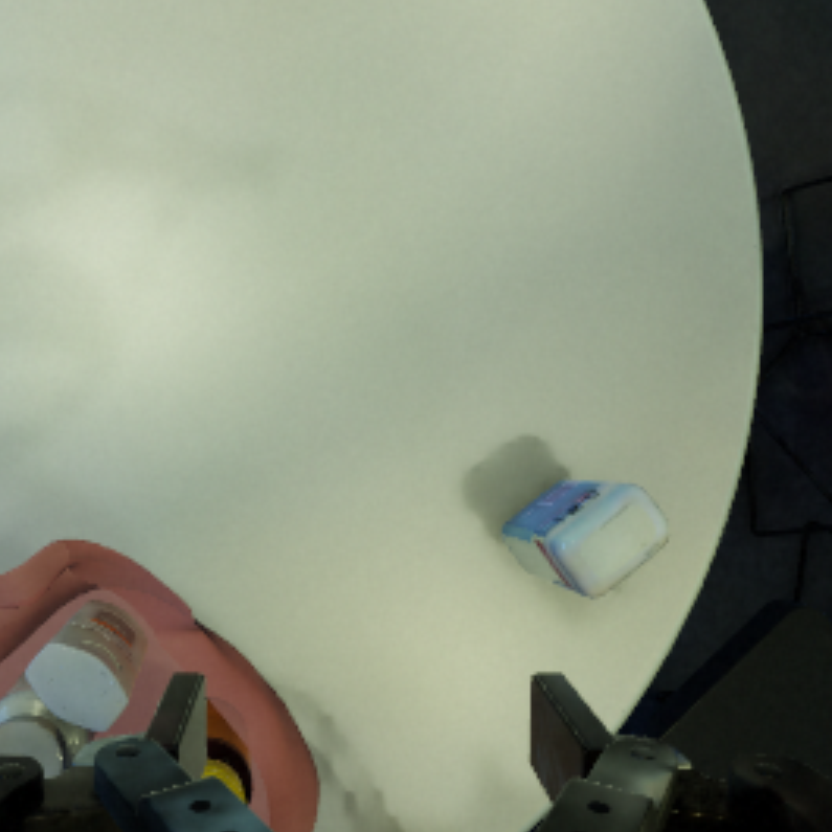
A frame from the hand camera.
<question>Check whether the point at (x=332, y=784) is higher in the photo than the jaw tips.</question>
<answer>No.</answer>
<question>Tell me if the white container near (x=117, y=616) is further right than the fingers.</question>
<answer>No.</answer>
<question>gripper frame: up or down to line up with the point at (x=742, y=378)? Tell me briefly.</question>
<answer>You'd move up.</answer>
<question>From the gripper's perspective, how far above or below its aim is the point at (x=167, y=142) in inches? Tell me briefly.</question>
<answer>Offset is 8.3 inches up.</answer>
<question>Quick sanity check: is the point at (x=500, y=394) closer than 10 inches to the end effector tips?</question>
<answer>No.</answer>
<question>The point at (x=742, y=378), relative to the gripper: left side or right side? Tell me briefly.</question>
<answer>Easy: right.</answer>
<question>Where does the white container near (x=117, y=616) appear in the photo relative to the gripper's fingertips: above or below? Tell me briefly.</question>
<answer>The white container near (x=117, y=616) appears above the gripper's fingertips in the photo.</answer>
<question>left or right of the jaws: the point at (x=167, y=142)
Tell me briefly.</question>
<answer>Should be left.</answer>
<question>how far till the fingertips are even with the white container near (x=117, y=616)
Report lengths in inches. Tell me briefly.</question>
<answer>Roughly 10.5 inches.</answer>
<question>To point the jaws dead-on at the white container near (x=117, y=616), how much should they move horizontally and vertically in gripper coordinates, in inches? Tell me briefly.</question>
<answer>It's 4.9 inches left and 2.5 inches down.</answer>
